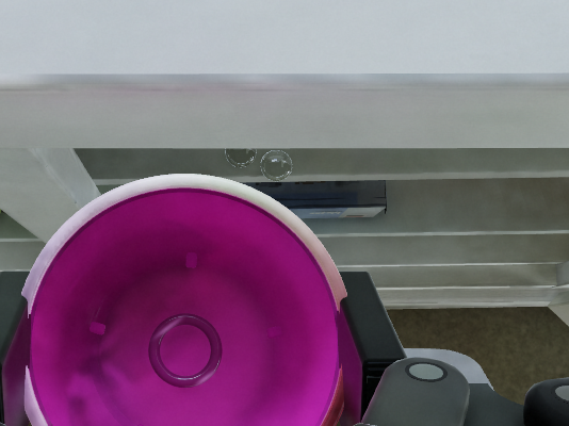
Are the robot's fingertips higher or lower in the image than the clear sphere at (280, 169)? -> lower
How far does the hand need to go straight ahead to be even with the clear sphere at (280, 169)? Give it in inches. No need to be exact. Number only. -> 16
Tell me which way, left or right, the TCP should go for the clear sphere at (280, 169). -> right
